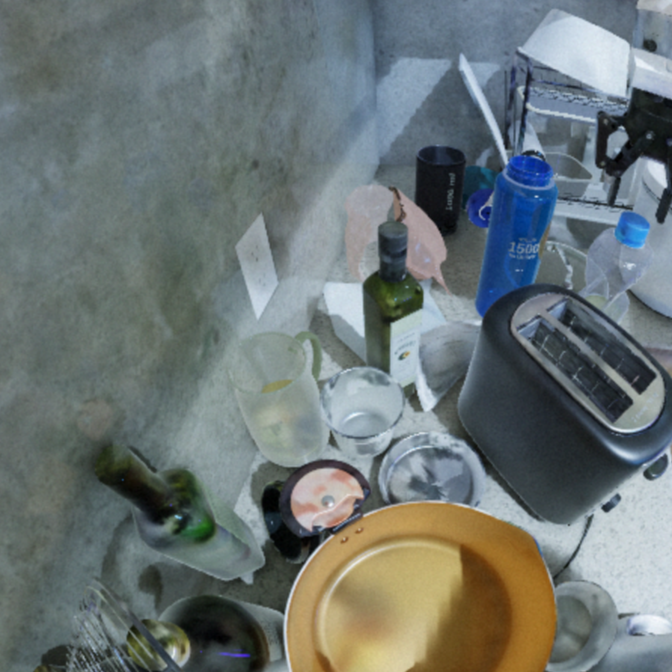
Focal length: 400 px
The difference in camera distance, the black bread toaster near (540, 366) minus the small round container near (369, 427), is -19.1 cm.
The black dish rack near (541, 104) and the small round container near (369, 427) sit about 79.9 cm from each other.
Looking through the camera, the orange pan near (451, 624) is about 34.3 cm away.
